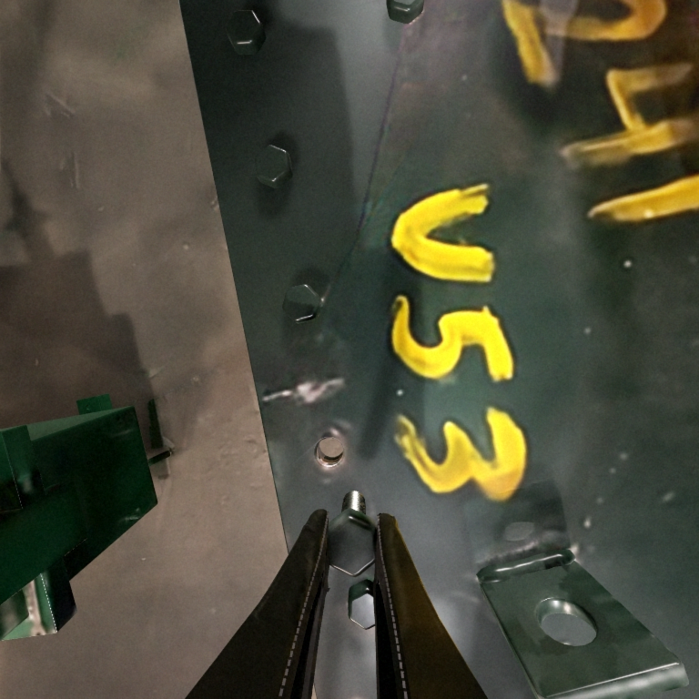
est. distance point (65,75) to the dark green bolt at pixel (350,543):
1568 mm
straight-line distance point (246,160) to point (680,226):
197 mm
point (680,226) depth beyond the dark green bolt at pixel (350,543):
41 mm
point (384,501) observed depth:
129 mm
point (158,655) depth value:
1010 mm
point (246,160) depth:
137 mm
